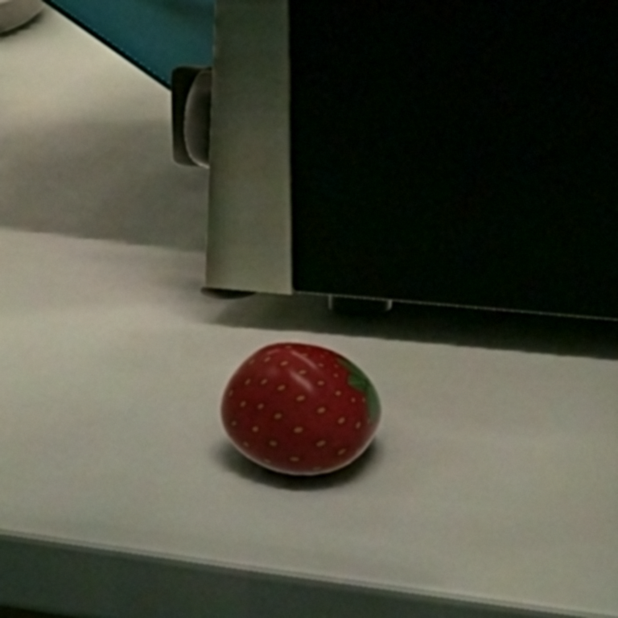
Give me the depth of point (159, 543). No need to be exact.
Roughly 58 centimeters.
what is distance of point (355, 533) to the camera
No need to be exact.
Close to 58 centimeters.
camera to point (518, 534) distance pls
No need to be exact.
About 58 centimeters from the camera.
